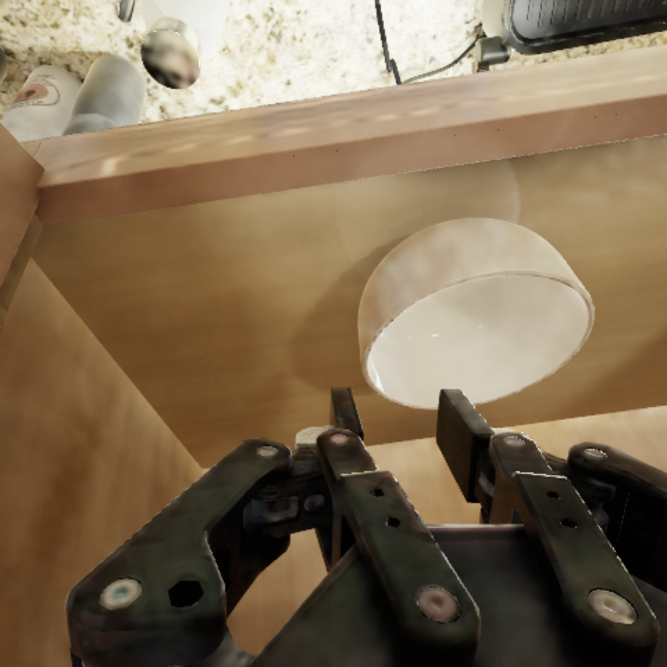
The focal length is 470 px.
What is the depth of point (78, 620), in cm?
6.8
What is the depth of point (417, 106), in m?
0.201
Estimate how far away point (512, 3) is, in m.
0.526
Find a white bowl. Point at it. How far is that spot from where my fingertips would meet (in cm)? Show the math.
Where the fingertips would meet: pixel (393, 412), depth: about 16.9 cm
White bowl: pixel (491, 288), depth: about 26.2 cm
Ahead = object depth - fingertip depth = 26.2 - 16.9 = 9.3 cm
Right of the fingertips: about 6.8 cm
Down from the fingertips: about -5.4 cm
Total distance = sqrt(ahead^2 + right^2 + down^2) = sqrt(9.3^2 + 6.8^2 + (-5.4)^2) = 12.7 cm
